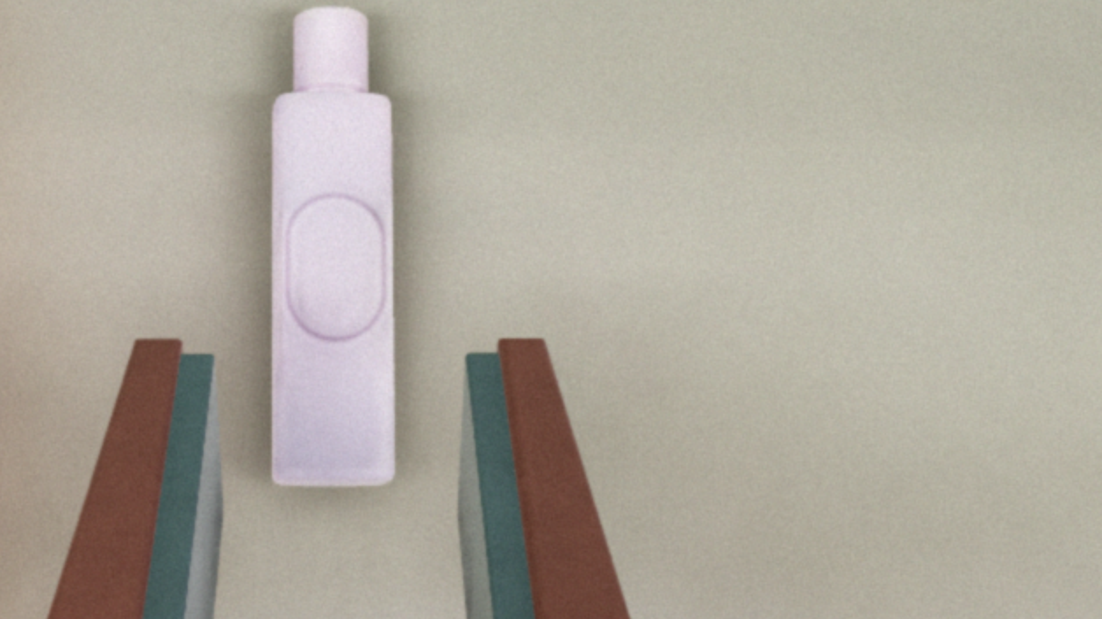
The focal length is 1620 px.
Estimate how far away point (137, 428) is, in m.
0.14
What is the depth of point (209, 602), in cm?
14.1
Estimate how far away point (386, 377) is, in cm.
18.4
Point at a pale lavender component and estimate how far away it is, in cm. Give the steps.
Pixel: (337, 441)
Endpoints: (333, 5), (333, 485)
Span in the image = 485 - 5 = 480 px
Actual span ~ 5.7 cm
Depth = focal length * actual span / span in the image = 1620 * 5.7 / 480 = 19.2 cm
